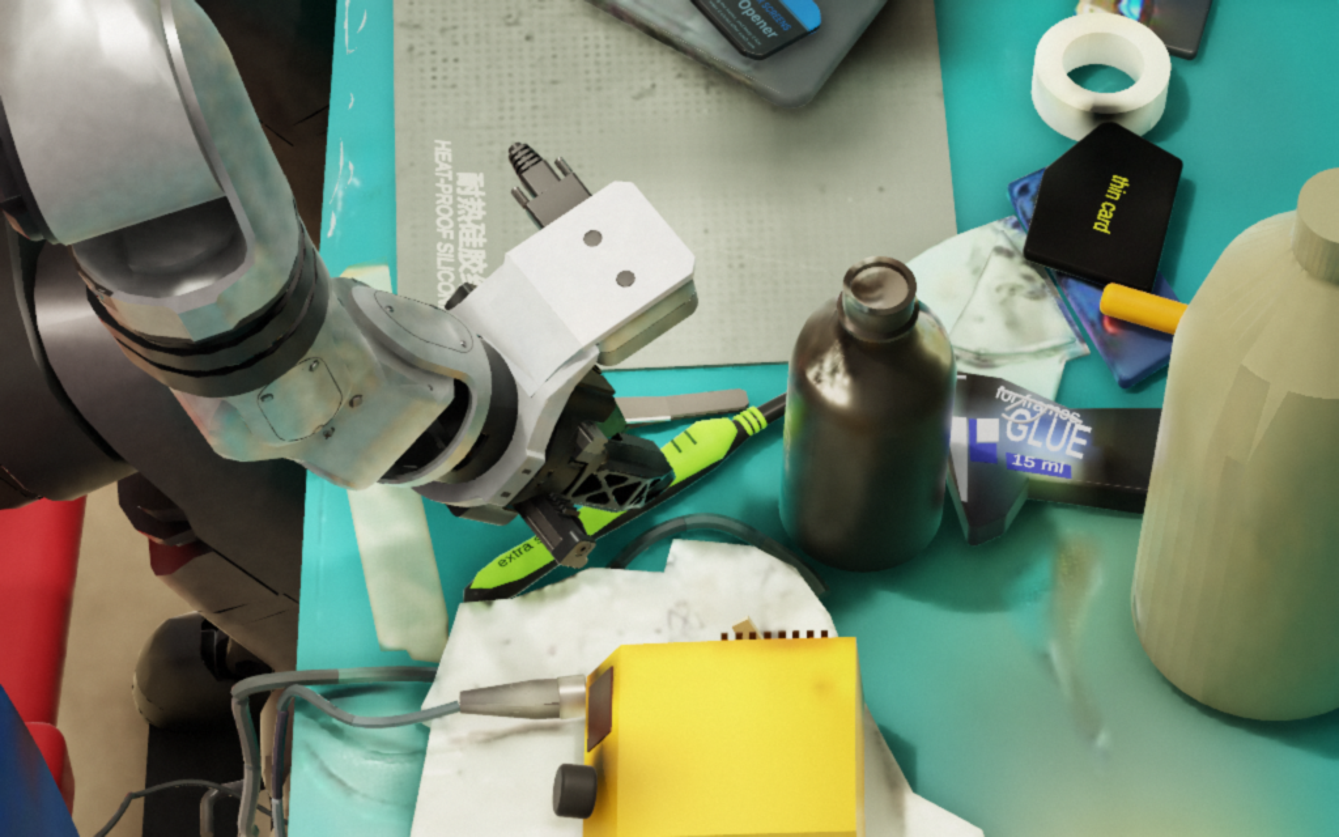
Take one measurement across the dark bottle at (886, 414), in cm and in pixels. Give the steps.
Physical size ≈ 5.7 cm
Edges: (785, 407), (951, 420)
Size in pixels = √((951 − 785)² + (420 − 407)²) = 167 px
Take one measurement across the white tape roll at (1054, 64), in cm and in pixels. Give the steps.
Physical size ≈ 5.2 cm
Edges: (1033, 77), (1168, 77)
Size in pixels = 1168 − 1033 = 135 px
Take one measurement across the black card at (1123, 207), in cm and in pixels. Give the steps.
Physical size ≈ 5.1 cm
Edges: (1039, 185), (1170, 220)
Size in pixels = √((1170 − 1039)² + (220 − 185)²) = 136 px
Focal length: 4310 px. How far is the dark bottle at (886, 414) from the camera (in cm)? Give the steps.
Depth = focal length × physical size / size in pixels = 4310 × 5.7 / 167 = 147.1 cm
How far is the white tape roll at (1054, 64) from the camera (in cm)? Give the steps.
Depth = focal length × physical size / size in pixels = 4310 × 5.2 / 135 = 166.0 cm
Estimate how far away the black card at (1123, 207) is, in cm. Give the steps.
Depth = focal length × physical size / size in pixels = 4310 × 5.1 / 136 = 161.6 cm
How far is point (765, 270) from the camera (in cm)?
161.1
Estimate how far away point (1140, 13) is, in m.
1.681
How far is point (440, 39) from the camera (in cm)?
167.5
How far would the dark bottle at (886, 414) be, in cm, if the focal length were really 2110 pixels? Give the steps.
Depth = focal length × physical size / size in pixels = 2110 × 5.7 / 167 = 72.0 cm
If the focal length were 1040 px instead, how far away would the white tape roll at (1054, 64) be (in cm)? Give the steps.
Depth = focal length × physical size / size in pixels = 1040 × 5.2 / 135 = 40.1 cm
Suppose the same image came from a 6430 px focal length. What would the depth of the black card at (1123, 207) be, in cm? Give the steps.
Depth = focal length × physical size / size in pixels = 6430 × 5.1 / 136 = 241.1 cm
